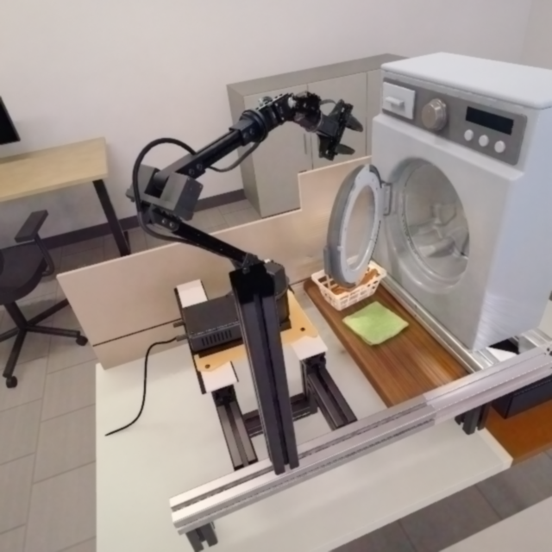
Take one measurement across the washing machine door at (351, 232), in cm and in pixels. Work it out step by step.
Real span ≈ 23.5 cm
Edge pixels: (339, 286), (368, 163)
Span in the image = sqrt((368 - 339)^2 + (286 - 163)^2) = 126 px
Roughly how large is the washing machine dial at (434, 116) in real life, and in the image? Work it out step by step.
Real span ≈ 4.9 cm
Edge pixels: (434, 99), (434, 130)
Span in the image = 130 - 99 = 31 px
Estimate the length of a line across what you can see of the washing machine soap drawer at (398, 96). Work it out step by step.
Real span ≈ 4.9 cm
Edge pixels: (394, 112), (402, 87)
Span in the image = sqrt((402 - 394)^2 + (112 - 87)^2) = 26 px
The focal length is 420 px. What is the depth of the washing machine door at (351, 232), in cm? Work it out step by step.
Distance from the camera = focal length * real span / span in the image = 420 * 23.5 / 126 = 78.3 cm
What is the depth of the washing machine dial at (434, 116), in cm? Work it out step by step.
Distance from the camera = focal length * real span / span in the image = 420 * 4.9 / 31 = 66.4 cm
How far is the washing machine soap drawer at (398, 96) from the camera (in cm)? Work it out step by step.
Distance from the camera = focal length * real span / span in the image = 420 * 4.9 / 26 = 79.2 cm
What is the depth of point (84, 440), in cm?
179.7
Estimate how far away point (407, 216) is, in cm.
94.1
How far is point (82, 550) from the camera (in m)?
1.440
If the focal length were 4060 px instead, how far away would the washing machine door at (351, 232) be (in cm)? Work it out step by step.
Distance from the camera = focal length * real span / span in the image = 4060 * 23.5 / 126 = 757.2 cm
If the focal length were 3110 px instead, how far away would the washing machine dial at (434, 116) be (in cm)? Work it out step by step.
Distance from the camera = focal length * real span / span in the image = 3110 * 4.9 / 31 = 491.6 cm
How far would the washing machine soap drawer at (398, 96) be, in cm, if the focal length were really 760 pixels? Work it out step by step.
Distance from the camera = focal length * real span / span in the image = 760 * 4.9 / 26 = 143.2 cm
